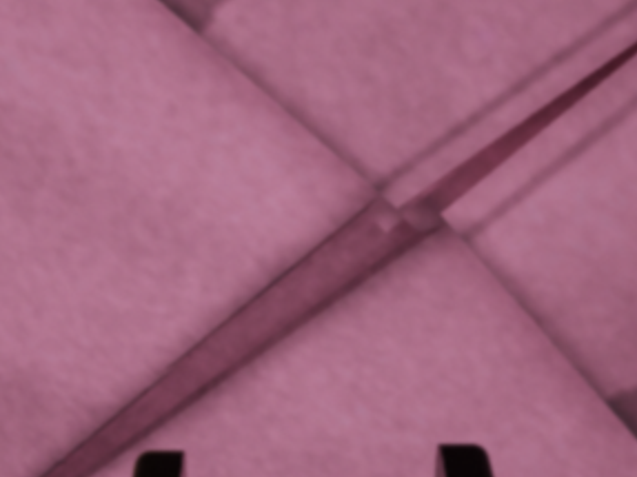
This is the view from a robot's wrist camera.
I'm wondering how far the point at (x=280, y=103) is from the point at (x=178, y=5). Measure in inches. 0.9
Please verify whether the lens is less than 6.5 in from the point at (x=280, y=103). no
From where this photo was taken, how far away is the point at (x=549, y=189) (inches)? 8.5
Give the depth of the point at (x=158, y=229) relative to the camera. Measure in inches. 9.5
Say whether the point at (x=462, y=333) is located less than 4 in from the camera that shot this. no
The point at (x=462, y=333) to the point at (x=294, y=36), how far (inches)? 2.6
